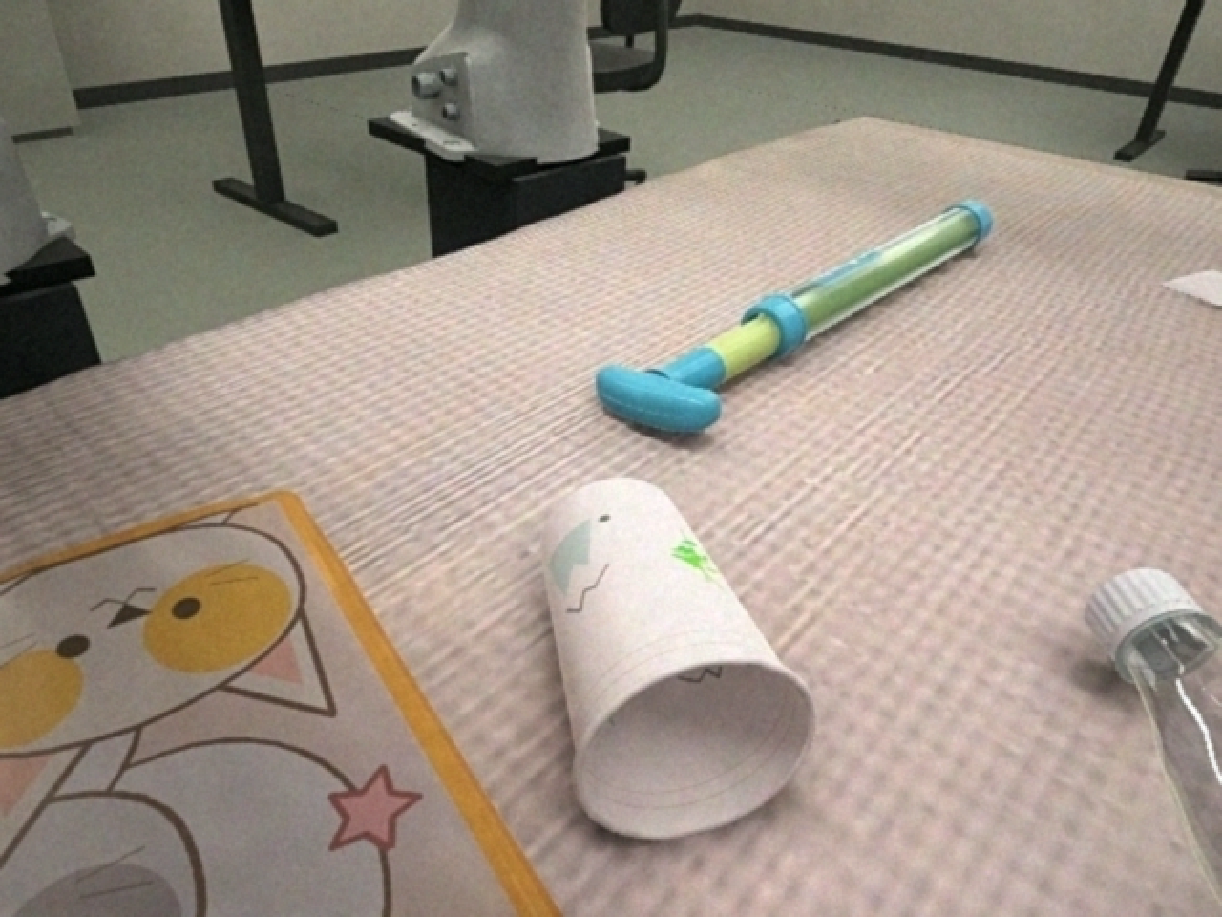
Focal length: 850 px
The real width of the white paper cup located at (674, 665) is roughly 2.3 inches.
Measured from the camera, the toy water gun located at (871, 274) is 20.6 inches away.
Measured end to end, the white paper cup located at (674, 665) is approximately 4.2 inches.
